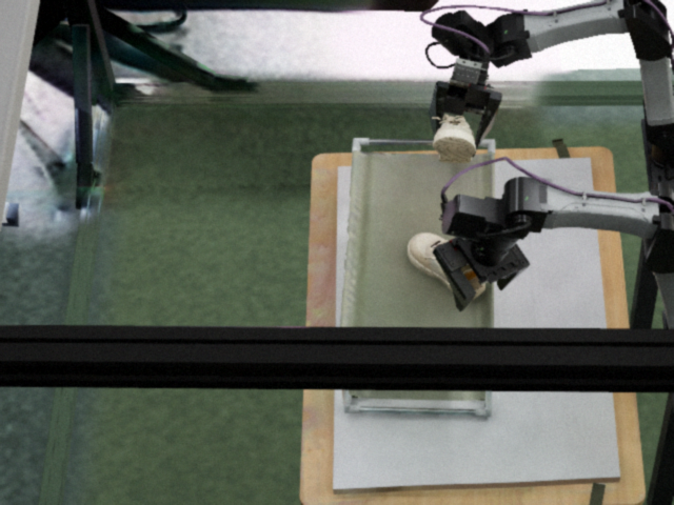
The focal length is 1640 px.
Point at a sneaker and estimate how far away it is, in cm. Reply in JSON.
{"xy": [453, 149], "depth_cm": 290.1}
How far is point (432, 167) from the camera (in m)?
3.041
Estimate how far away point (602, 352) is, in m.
1.316
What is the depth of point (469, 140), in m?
2.857
